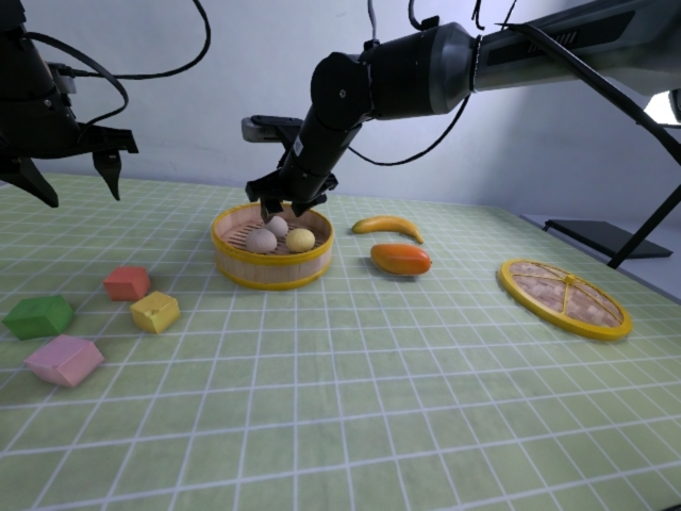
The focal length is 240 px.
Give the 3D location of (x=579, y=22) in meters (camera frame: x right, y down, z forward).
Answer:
(0.129, -0.126, 0.130)

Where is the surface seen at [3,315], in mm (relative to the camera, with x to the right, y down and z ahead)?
(-415, 74, 297)

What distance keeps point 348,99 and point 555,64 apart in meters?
0.140

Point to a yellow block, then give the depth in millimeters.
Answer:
(146, 313), 290 millimeters

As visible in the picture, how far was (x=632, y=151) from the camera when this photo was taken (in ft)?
3.153

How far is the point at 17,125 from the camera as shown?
0.706ft

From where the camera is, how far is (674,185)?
110.7 cm

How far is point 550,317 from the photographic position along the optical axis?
1.393 feet

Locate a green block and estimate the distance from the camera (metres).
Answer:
(26, 326), 0.269 metres

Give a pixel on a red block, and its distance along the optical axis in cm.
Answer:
(119, 287), 32.8 cm

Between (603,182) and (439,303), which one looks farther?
(603,182)

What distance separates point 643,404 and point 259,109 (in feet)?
3.053

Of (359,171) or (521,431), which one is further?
(359,171)

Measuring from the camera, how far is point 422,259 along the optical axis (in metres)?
0.457

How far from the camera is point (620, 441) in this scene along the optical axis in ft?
0.904

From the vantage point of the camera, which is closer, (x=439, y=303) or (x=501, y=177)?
(x=439, y=303)

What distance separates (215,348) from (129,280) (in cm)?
15.8

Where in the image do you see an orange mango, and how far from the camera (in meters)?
[407, 256], 0.458 meters

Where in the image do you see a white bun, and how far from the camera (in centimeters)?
[265, 241], 41.8 centimeters

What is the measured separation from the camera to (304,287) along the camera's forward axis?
0.416 metres

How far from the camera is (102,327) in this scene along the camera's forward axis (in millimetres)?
304

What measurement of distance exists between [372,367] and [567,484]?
20.9 centimetres

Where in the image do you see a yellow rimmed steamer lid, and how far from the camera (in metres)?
(565, 301), 0.438 metres
